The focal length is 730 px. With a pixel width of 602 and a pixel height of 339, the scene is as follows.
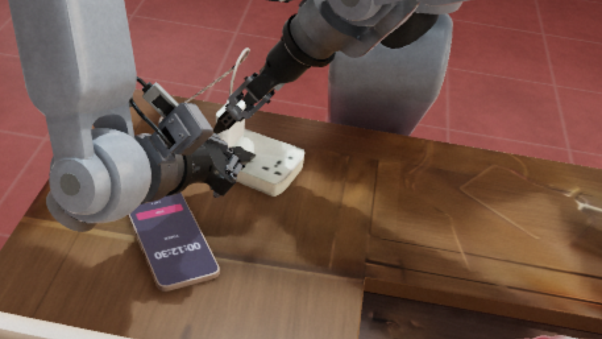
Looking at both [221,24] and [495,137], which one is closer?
[495,137]

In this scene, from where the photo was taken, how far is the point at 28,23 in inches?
26.24

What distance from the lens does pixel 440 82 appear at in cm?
106.2

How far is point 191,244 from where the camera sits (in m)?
0.878

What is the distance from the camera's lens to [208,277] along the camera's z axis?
0.845m

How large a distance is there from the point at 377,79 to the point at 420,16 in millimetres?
110

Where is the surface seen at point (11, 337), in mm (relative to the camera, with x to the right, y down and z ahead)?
(-279, 161, 696)

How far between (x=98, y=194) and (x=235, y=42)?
205.4cm

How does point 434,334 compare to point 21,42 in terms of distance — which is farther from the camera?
point 434,334

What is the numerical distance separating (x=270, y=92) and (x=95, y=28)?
0.921ft

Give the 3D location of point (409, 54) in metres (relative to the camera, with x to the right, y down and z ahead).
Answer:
(0.155, -0.164, 1.047)

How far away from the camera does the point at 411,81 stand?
106.3cm

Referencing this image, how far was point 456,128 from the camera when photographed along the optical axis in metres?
2.398

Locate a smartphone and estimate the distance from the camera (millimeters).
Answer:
(164,243), 875 millimeters

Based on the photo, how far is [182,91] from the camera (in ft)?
7.882

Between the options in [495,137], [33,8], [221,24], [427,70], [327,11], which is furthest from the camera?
[221,24]

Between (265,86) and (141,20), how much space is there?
1975 millimetres

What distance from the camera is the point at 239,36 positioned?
2.721 m
